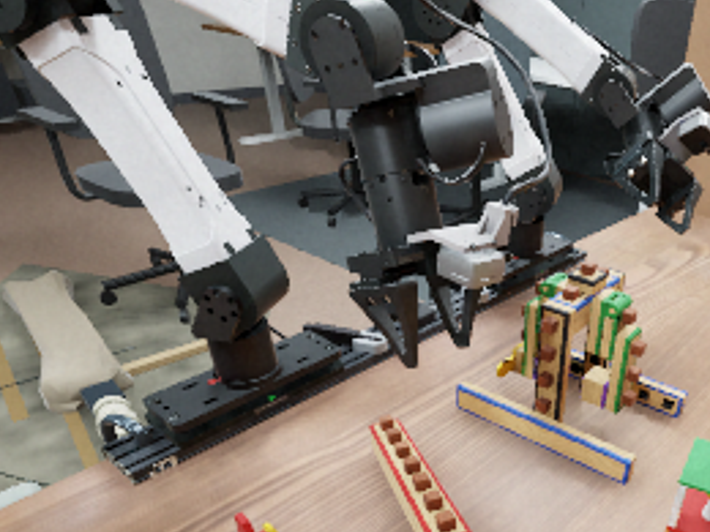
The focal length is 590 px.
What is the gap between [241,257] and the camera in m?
0.628

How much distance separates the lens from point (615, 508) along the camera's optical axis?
0.491 meters

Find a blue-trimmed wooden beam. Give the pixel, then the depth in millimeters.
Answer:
[572, 443], 554 millimeters

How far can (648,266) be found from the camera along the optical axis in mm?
1009

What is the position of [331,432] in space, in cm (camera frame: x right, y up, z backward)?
(-2.1, -18.6, -66.2)

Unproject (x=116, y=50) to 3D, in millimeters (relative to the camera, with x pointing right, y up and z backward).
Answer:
(-168, 154, -611)

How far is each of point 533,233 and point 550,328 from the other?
0.418 meters

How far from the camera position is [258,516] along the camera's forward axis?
55.8 cm

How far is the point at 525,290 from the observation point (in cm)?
95.1

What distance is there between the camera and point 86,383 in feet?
6.821

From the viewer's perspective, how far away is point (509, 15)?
2.773ft

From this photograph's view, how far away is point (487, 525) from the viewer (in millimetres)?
500
